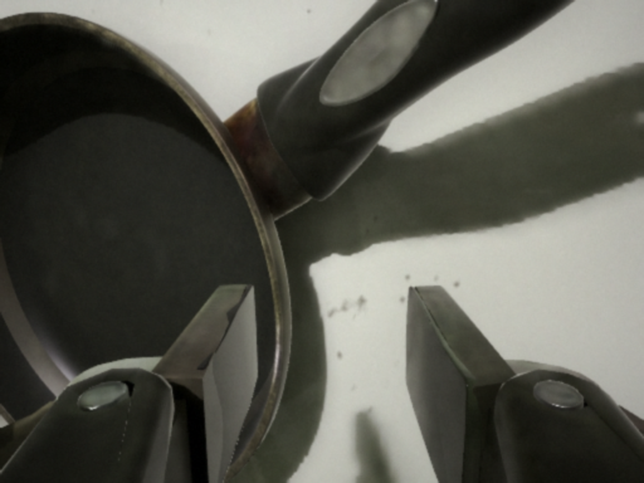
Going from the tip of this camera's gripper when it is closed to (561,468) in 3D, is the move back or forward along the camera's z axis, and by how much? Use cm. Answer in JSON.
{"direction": "back", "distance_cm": 5.7}

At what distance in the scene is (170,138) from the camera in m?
0.195

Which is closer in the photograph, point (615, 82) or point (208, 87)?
point (615, 82)

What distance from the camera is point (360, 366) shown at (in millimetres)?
187

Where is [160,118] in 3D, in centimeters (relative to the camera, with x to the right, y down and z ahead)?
(-6.8, -5.2, 19.5)

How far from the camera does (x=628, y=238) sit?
138 mm

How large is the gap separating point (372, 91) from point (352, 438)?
148 millimetres

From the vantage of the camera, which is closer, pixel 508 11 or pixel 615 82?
pixel 508 11

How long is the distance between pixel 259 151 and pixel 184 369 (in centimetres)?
9.5

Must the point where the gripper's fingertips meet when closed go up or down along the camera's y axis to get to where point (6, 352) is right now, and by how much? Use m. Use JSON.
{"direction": "down", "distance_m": 0.042}

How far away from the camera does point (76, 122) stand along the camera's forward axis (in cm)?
21.5

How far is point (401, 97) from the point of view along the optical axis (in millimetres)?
107

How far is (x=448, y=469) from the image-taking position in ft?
0.206

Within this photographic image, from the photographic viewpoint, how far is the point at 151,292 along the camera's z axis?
221mm

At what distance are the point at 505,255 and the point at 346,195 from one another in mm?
60

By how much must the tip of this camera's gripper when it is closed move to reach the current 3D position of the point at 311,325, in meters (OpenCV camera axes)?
(-0.006, 0.017, 0.099)

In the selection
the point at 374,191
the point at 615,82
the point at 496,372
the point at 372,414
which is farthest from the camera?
the point at 372,414

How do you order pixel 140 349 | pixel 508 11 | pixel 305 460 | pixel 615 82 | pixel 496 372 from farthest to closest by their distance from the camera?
pixel 140 349, pixel 305 460, pixel 615 82, pixel 508 11, pixel 496 372

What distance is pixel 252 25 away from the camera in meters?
0.172

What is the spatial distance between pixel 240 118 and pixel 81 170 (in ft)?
0.382

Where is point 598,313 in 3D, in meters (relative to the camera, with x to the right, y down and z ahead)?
(0.088, 0.023, 0.146)

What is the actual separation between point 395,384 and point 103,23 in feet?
0.644

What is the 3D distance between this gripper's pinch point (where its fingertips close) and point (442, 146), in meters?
0.088

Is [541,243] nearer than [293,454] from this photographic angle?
Yes

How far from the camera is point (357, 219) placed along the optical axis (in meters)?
0.173

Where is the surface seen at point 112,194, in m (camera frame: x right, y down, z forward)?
(-0.098, -0.022, 0.216)

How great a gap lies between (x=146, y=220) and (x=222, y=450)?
0.540 ft
